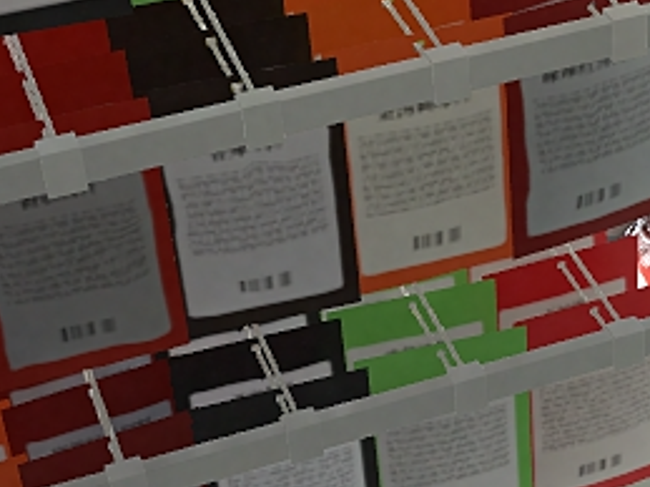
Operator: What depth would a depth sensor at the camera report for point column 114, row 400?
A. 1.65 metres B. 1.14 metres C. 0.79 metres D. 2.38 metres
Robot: A.
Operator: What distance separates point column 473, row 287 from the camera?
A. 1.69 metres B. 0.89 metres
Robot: A.
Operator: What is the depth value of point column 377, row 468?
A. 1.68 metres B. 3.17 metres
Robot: A.
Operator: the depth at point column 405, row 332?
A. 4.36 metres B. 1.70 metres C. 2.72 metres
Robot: B.
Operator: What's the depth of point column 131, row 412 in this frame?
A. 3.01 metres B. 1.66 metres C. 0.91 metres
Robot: B.
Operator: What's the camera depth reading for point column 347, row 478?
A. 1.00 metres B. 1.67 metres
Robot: B.
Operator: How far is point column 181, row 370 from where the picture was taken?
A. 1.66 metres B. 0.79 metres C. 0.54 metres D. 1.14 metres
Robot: A.
